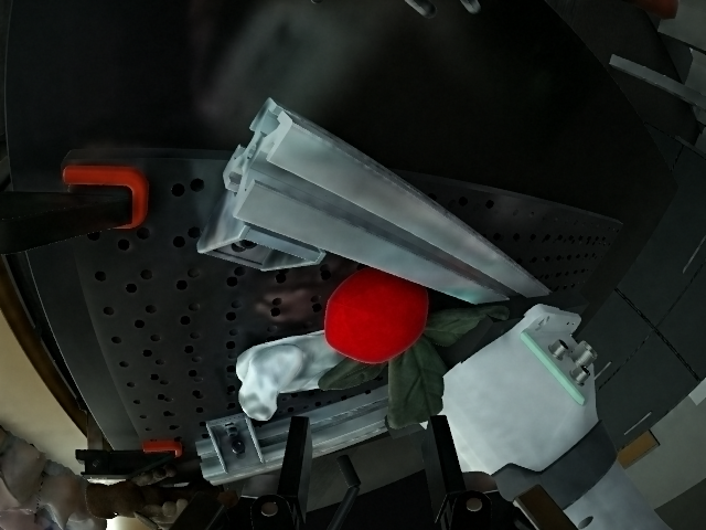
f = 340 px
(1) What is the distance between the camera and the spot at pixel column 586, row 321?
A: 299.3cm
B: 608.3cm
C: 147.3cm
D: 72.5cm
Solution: D
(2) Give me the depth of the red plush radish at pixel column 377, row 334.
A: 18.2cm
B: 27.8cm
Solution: A
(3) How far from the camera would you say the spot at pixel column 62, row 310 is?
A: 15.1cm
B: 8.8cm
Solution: A
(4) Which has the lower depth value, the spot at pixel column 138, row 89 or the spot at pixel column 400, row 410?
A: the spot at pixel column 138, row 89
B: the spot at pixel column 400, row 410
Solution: A
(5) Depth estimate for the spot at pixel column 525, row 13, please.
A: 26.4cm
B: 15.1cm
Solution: B
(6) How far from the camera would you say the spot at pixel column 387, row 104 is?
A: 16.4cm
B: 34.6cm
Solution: A
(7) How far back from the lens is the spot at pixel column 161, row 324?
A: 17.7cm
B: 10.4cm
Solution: A
